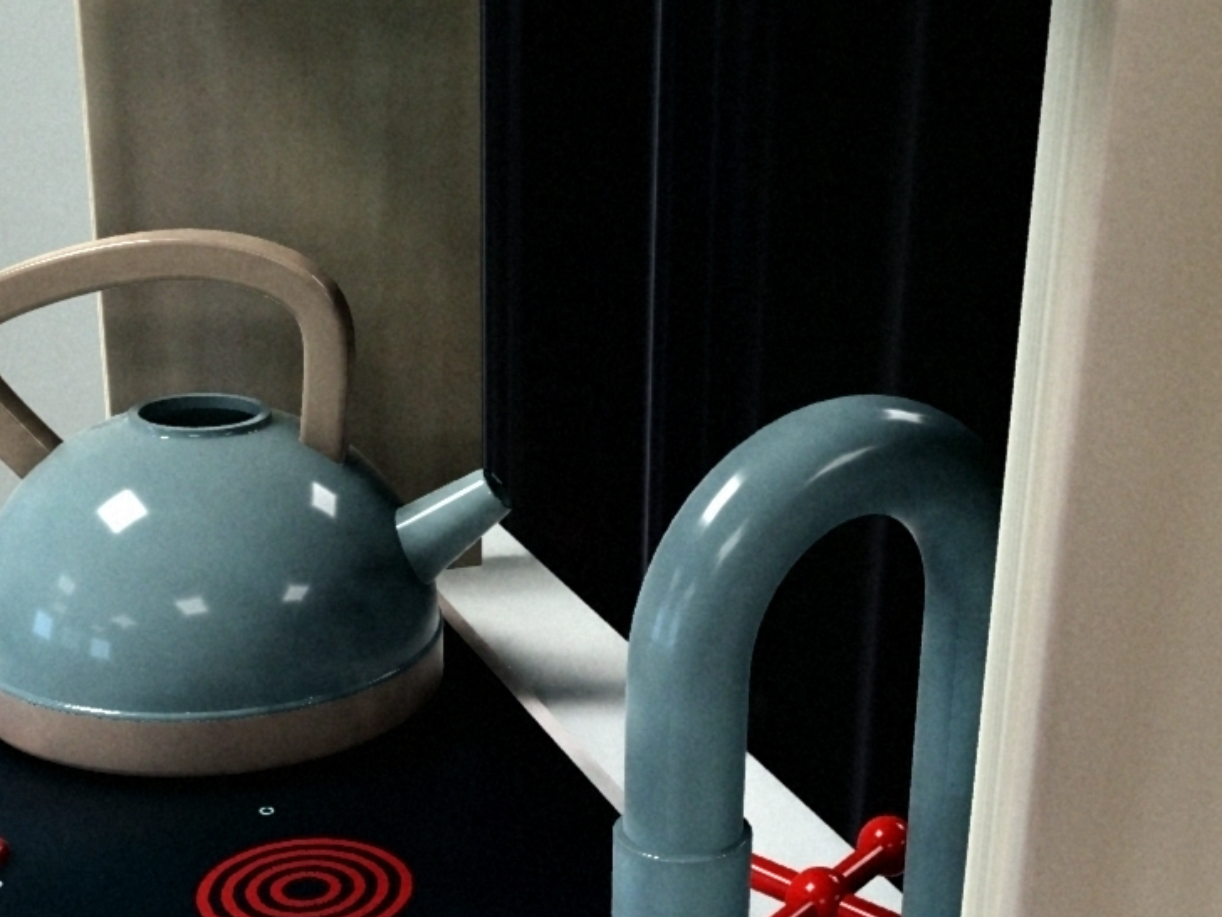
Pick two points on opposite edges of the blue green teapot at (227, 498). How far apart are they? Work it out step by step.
Physical span ~ 14.5 cm
Edges: (189, 228), (266, 770)
Span in pixels = sqrt((266 - 189)**2 + (770 - 228)**2) = 547 px
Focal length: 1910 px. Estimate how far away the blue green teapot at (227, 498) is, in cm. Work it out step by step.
Distance from the camera = focal length * physical span / span in pixels = 1910 * 14.5 / 547 = 50.6 cm
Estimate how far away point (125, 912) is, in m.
0.438
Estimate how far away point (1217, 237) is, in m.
0.146
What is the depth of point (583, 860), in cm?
47.3
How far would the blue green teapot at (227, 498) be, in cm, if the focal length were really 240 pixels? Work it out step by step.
Distance from the camera = focal length * physical span / span in pixels = 240 * 14.5 / 547 = 6.4 cm
